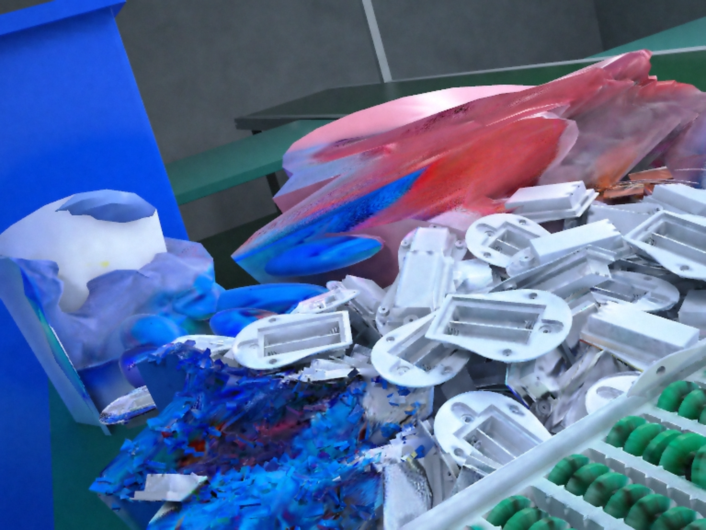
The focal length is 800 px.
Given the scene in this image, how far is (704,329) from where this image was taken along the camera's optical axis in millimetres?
471

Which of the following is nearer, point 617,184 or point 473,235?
point 473,235

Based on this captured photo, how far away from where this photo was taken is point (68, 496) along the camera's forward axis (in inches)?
25.12

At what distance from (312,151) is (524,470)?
1.689 ft

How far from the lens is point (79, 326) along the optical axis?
73.9 centimetres

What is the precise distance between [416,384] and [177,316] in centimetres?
35.1

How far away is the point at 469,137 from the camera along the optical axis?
64.1 centimetres

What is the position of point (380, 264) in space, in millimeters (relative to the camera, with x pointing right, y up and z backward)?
(24, 0, -707)

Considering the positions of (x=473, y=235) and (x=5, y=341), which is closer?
(x=473, y=235)

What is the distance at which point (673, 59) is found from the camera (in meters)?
1.888

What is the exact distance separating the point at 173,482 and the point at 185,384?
0.072 m

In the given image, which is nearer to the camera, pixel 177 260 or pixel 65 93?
pixel 177 260

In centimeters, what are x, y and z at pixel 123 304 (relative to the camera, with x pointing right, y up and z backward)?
(-21.4, -3.6, -74.8)

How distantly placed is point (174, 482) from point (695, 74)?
149.9cm

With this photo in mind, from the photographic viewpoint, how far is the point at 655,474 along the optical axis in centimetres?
32.9

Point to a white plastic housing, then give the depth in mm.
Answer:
(457, 323), 473 mm

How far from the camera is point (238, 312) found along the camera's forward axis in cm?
69.4

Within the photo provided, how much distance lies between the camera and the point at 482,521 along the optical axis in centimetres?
33.4
